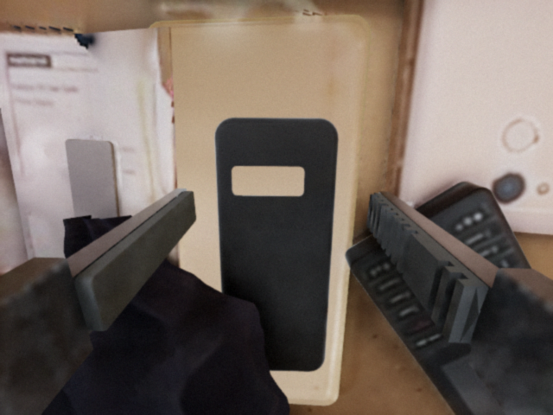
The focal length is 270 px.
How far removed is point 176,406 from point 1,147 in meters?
0.12

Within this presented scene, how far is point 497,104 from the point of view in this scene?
0.10 m

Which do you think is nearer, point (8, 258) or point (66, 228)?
point (66, 228)

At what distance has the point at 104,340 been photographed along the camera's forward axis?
0.09m

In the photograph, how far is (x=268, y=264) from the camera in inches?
4.39

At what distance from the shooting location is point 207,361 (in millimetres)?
93

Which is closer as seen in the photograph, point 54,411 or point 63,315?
point 63,315

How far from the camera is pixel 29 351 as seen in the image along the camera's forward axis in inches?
1.49

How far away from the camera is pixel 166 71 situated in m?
0.10

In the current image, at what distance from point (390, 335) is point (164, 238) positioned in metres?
0.12

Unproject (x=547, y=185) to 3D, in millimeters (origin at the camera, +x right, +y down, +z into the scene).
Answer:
(105, -9, 104)

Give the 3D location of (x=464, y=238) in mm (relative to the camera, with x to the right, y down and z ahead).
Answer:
(68, 11, 97)

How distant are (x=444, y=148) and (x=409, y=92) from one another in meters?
0.03

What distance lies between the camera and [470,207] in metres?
0.09

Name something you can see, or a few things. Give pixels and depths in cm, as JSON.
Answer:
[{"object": "small grey rectangle", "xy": [88, 200], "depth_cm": 11.3}, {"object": "black back cover", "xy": [282, 249], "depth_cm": 11.0}]

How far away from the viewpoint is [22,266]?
0.04 m

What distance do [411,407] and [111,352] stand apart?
14.8 cm
